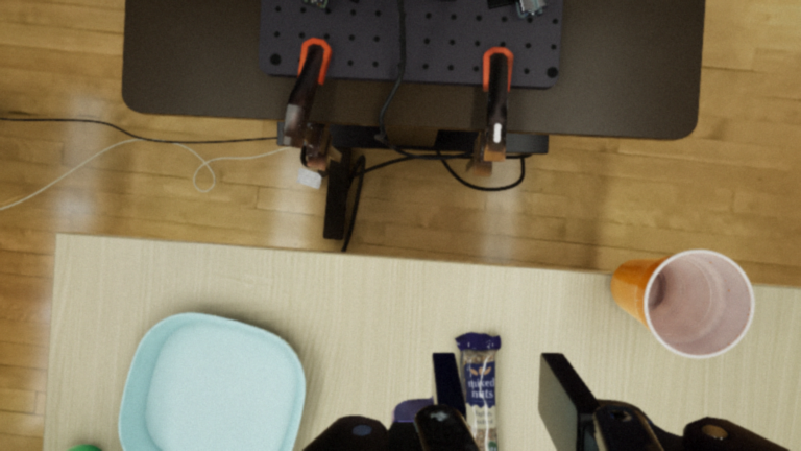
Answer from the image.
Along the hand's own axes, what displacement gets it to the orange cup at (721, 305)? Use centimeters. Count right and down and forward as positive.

(25.5, 6.5, 29.0)

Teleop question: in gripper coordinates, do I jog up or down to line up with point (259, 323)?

down

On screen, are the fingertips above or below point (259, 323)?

below

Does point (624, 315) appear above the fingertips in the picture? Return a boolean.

true

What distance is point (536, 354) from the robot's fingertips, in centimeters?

41.0

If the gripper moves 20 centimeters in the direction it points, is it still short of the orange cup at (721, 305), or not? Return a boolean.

true

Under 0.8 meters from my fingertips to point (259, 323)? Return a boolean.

true

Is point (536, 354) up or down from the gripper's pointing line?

down

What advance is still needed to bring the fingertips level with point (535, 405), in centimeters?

35.9

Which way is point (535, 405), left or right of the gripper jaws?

right

